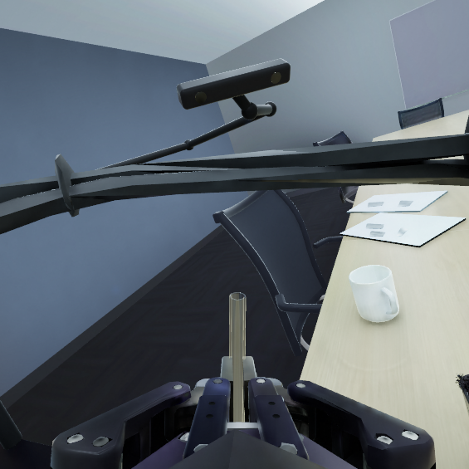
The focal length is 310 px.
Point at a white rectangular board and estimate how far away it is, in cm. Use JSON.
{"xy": [383, 229], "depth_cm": 101.6}
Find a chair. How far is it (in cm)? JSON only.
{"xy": [293, 299], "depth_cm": 117.0}
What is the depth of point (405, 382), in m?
0.467
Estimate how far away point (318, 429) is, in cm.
14.3
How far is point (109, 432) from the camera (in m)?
0.108
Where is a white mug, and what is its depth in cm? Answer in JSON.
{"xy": [373, 304], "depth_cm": 59.3}
